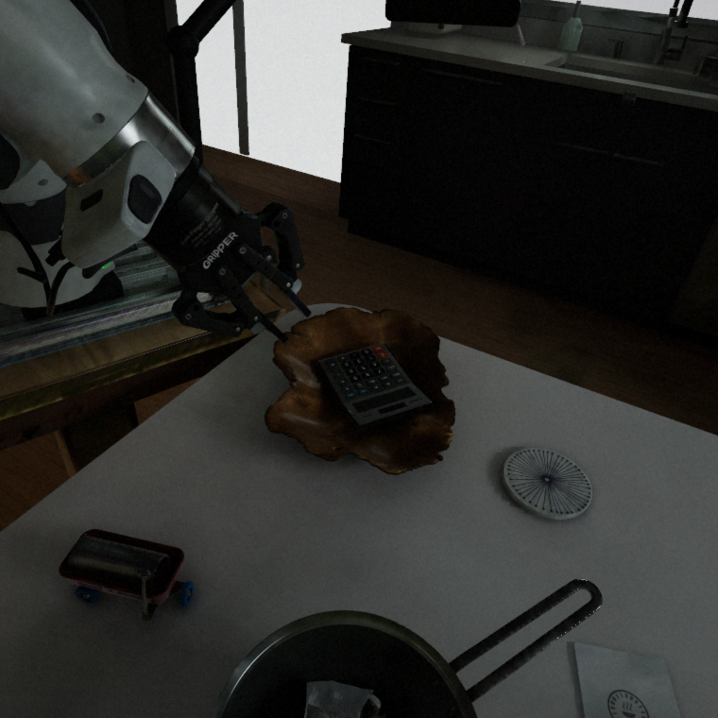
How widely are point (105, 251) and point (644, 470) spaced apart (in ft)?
2.125

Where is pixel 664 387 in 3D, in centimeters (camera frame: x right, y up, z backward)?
(112.4, -10.6, -202.6)

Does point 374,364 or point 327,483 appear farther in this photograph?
point 374,364

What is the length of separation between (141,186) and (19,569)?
0.399m

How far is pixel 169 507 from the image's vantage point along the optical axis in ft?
1.944

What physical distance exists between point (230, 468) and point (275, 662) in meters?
0.274

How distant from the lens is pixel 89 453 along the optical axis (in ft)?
2.720

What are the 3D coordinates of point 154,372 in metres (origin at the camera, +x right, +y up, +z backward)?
(-0.302, -0.020, -0.815)

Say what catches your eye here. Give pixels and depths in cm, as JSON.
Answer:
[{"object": "steel cylinder", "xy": [118, 556], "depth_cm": 48.2}, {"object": "calculator", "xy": [386, 394], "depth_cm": 71.0}, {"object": "white round disc", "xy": [556, 492], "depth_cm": 63.4}, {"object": "metal pot", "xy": [286, 675], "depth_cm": 42.2}]

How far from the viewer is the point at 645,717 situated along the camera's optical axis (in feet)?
1.503

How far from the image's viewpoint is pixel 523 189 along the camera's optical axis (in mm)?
2258

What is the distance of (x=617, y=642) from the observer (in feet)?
1.669

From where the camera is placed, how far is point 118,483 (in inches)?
24.16

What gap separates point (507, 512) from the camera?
2.028 feet

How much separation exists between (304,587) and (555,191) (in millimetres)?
2067

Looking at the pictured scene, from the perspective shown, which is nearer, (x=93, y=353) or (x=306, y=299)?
(x=93, y=353)

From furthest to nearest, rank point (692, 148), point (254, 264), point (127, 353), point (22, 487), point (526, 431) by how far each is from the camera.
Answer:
1. point (692, 148)
2. point (22, 487)
3. point (127, 353)
4. point (526, 431)
5. point (254, 264)

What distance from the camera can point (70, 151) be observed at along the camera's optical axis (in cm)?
35.3
